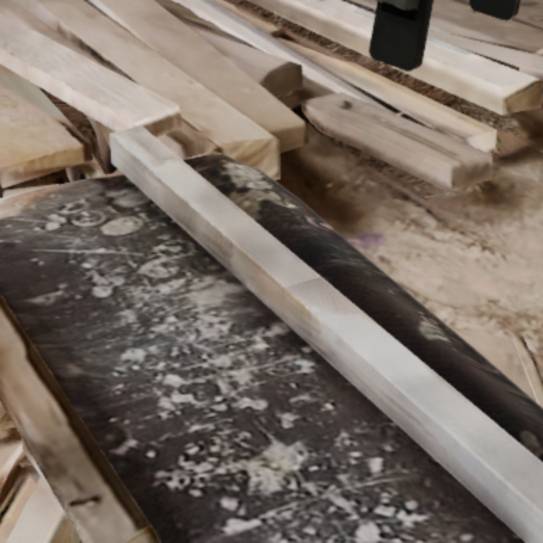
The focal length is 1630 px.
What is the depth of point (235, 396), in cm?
84.3
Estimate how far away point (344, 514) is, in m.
0.750
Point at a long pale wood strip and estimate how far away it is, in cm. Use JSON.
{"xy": [340, 25], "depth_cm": 264.2}
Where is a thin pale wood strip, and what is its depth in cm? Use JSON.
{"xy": [479, 465], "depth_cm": 75.0}
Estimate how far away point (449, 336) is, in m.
0.906
